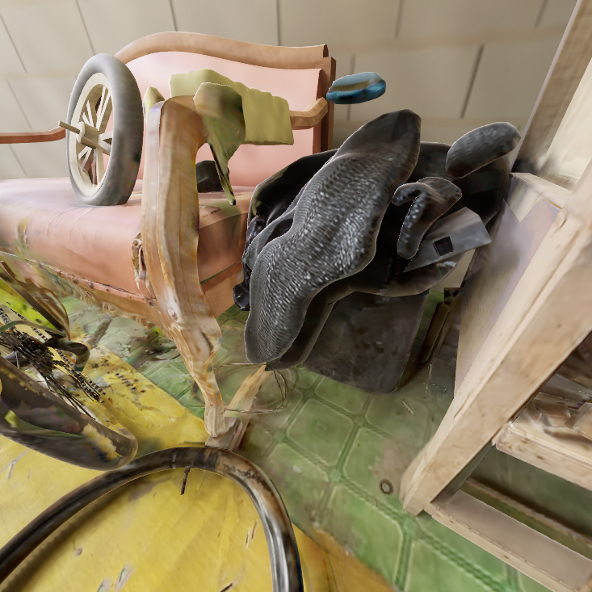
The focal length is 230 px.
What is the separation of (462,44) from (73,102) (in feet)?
3.535

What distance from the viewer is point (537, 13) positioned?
0.667 m

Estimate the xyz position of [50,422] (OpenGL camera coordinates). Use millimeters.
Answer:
(-283, -147, -276)

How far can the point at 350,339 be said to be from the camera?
55.8 centimetres

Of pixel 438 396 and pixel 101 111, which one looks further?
pixel 438 396

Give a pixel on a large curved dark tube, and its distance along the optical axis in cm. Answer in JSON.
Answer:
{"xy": [284, 535], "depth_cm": 34.0}

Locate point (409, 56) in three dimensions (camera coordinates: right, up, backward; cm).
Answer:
(37.5, 78.6, -77.1)

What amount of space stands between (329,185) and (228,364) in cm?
65.8

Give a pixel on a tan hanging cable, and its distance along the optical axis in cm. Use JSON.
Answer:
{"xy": [587, 589], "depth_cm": 28.3}

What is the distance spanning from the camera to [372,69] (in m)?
0.809

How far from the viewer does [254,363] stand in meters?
0.393

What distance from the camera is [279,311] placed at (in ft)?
0.926

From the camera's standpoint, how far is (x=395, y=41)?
763 millimetres

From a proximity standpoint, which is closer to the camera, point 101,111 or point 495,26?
point 101,111

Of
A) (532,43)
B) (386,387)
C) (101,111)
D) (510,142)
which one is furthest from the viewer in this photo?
(532,43)

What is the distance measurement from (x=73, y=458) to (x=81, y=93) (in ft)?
2.146

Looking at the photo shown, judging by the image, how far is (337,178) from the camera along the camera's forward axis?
243mm

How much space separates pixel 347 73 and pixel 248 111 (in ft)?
2.433

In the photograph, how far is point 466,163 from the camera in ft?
0.953
